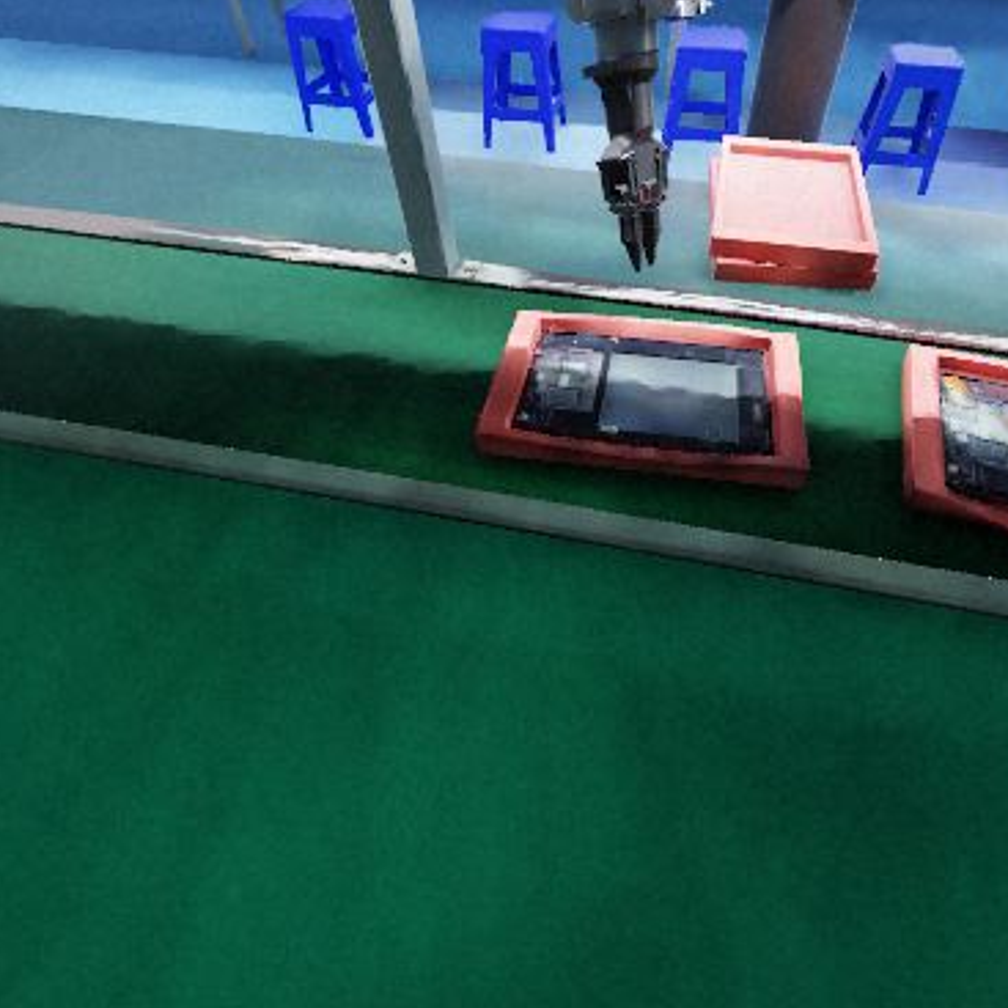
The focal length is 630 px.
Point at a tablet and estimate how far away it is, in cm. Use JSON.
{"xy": [660, 377], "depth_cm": 69.8}
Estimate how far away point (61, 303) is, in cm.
80.4
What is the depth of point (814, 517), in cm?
59.7
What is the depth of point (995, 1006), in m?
0.364
